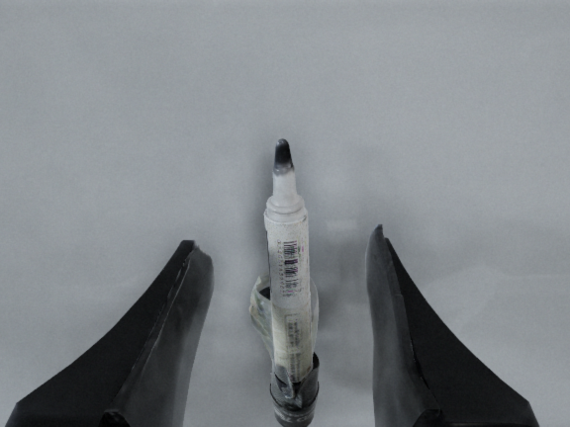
Does the whiteboard marker at x=295, y=303 fall at a range of less than 30 cm from the camera?
Yes.
Could you estimate how far the point at x=360, y=398 is from the camera? No need to be exact.
Around 22 cm.
Is the separation between the point at x=493, y=189 and the camera under 7 cm?
No.
depth of the point at x=108, y=87
No need to be exact.
Around 13 cm.
